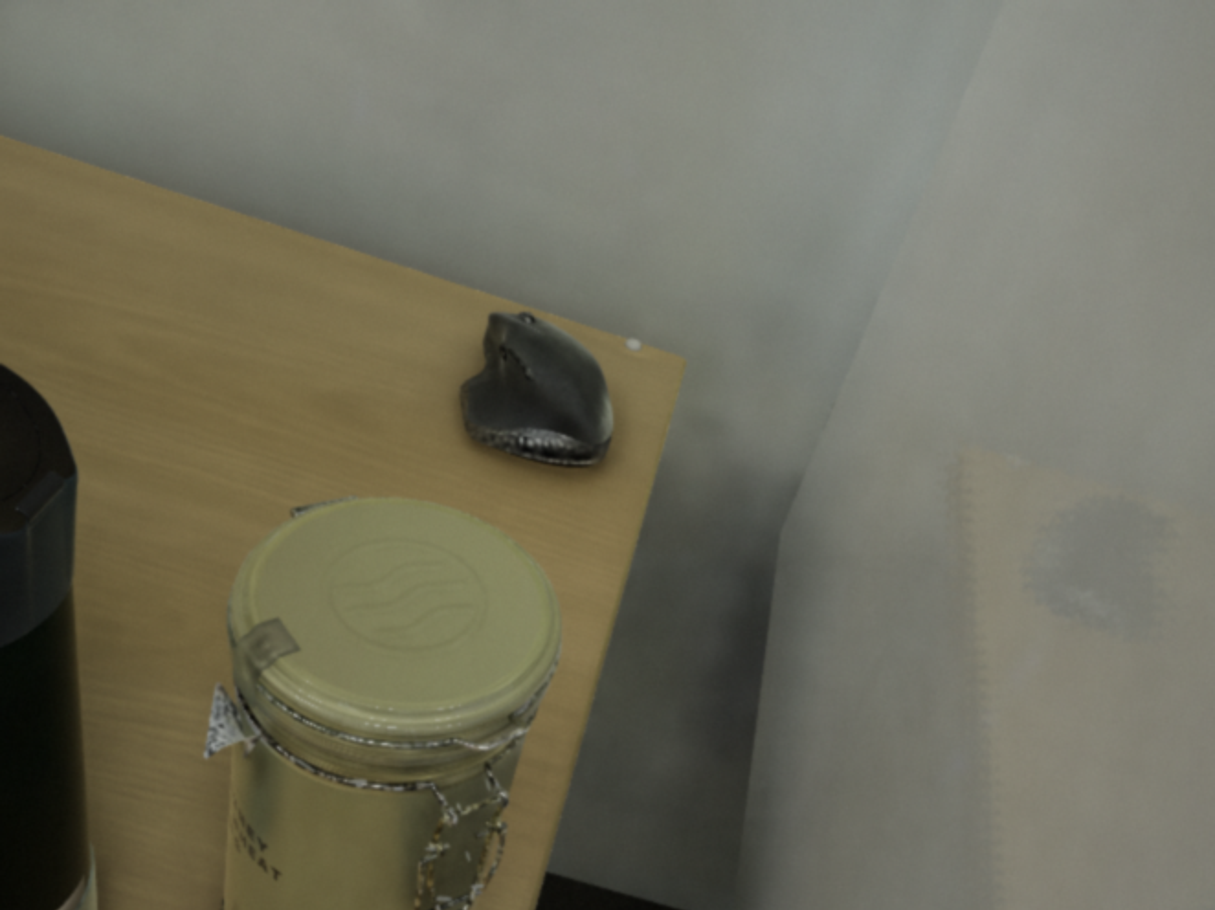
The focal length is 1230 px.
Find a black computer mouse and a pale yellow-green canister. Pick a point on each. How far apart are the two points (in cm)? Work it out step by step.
Black computer mouse: pixel (538, 410), depth ≈ 68.1 cm
Pale yellow-green canister: pixel (377, 611), depth ≈ 34.6 cm
Offset in the image plane ≈ 8.9 cm
Depth offset = 68.1 - 34.6 = 33.5 cm
Straight-line distance = √(offset in the image plane² + depth offset²) = √(8.9² + 33.5²) = 34.7 cm
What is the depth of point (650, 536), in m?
1.049
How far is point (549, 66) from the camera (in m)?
0.811
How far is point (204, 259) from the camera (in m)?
0.741
